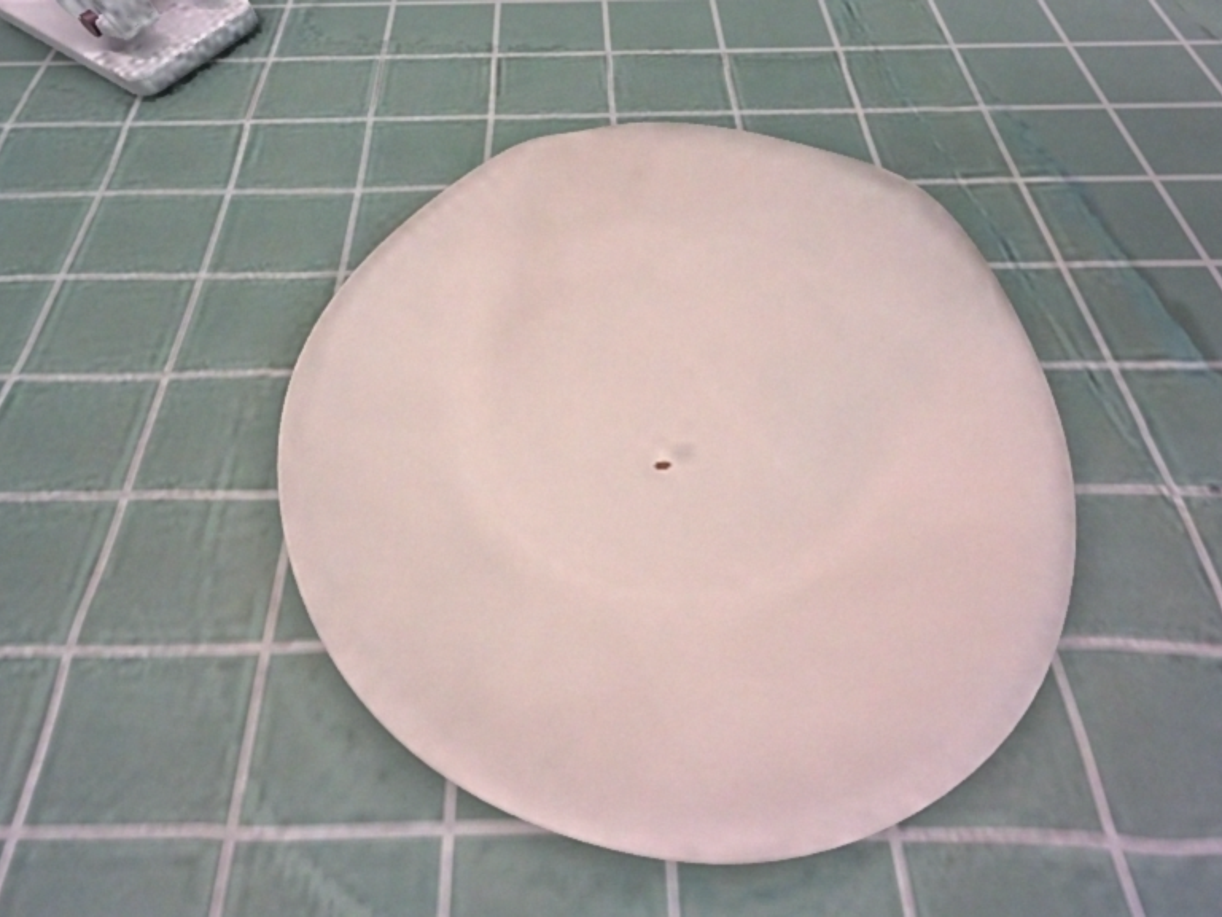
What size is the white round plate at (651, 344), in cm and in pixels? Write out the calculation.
Actual size: about 19.2 cm
Edges: (278, 493), (1073, 493)
Size in pixels = 1073 - 278 = 795 px
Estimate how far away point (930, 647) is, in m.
0.114
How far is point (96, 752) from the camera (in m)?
0.117
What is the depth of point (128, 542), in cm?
13.6
